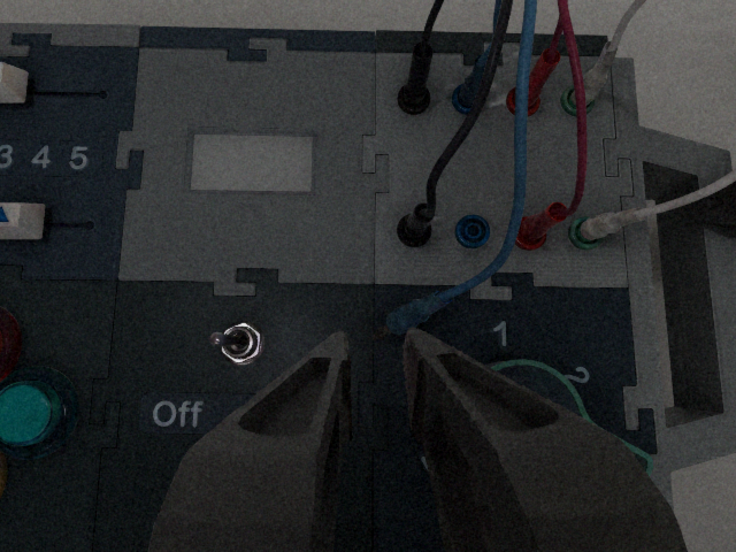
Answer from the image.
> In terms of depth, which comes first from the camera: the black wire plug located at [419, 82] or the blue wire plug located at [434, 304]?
blue wire plug
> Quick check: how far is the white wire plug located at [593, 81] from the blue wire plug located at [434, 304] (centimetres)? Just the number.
11.2
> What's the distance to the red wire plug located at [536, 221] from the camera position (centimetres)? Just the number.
19.5
